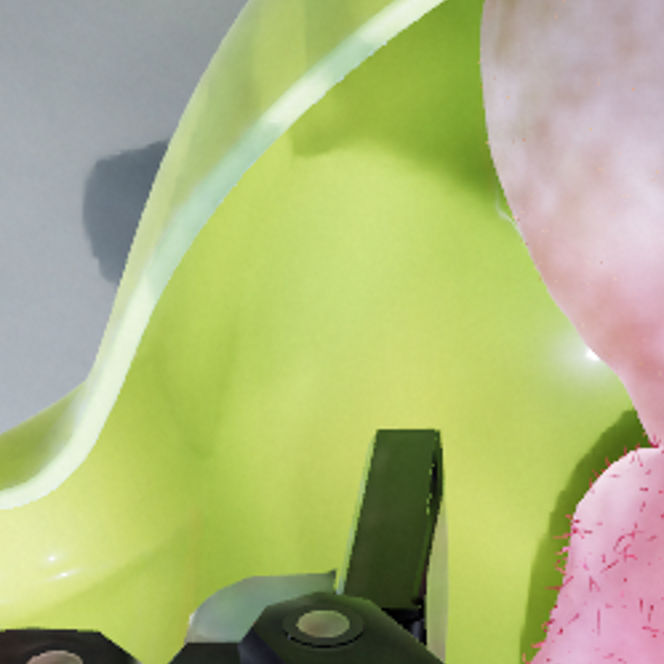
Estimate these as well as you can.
which of the surface at <268, 348> and the surface at <185, 652> does the camera see from farther away

the surface at <268, 348>

which of the surface at <446, 377> and the surface at <622, 374> does the camera see from farther away

the surface at <446, 377>

what is distance of the surface at <329, 286> to the camera

~24.9 centimeters

